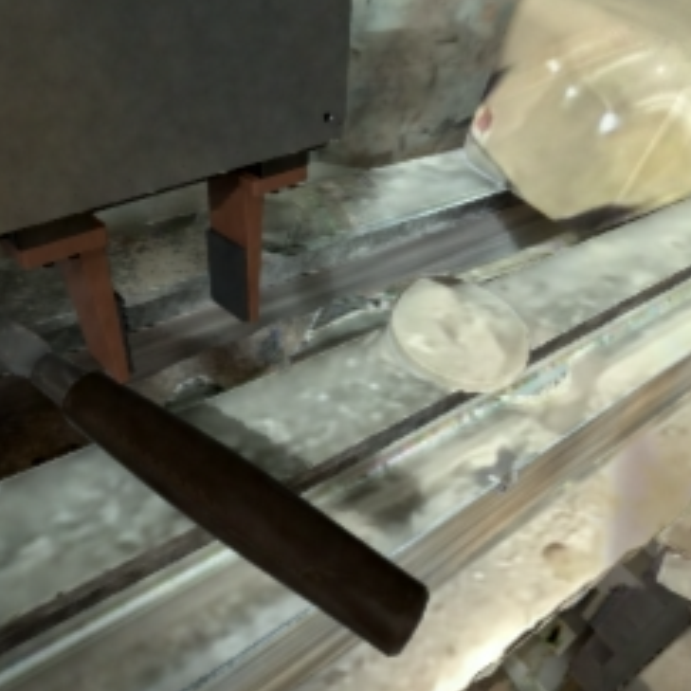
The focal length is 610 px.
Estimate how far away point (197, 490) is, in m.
0.233
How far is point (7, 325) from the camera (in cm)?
30.4
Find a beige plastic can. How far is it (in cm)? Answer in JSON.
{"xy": [570, 78], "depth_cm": 43.5}
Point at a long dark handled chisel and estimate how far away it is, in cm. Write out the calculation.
Position in the image: (123, 413)
Endpoints: (138, 480), (181, 418)
Apparent size = sqrt((181 - 138)^2 + (480 - 418)^2) = 75 px
Actual size: about 3.0 cm
Depth = focal length * actual size / apparent size = 610 * 3.0 / 75 = 24.4 cm
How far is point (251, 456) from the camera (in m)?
0.280
